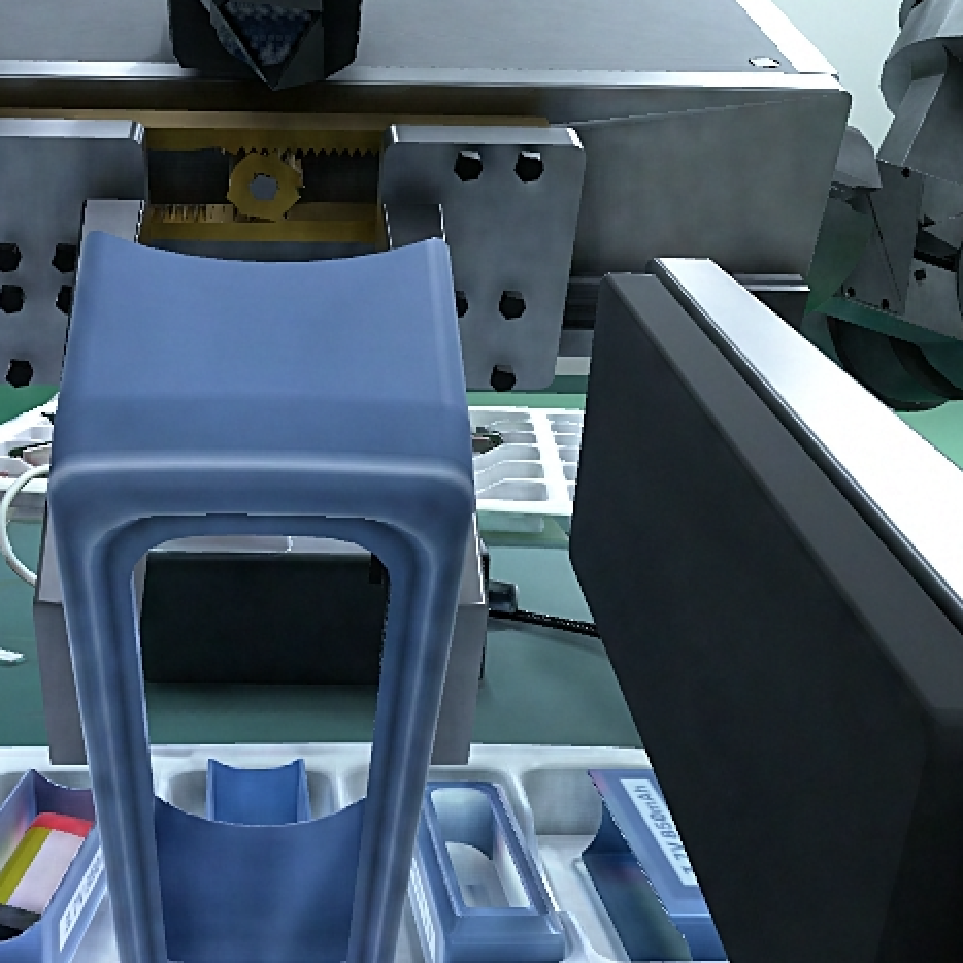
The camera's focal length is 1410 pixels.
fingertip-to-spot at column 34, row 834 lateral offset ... 0.064 meters to the left
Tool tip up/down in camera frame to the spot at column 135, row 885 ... down
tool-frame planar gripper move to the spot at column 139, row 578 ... 0.015 meters to the left and 0.038 meters down
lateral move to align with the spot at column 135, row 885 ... 0.013 meters to the left
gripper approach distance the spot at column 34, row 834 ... 0.208 meters
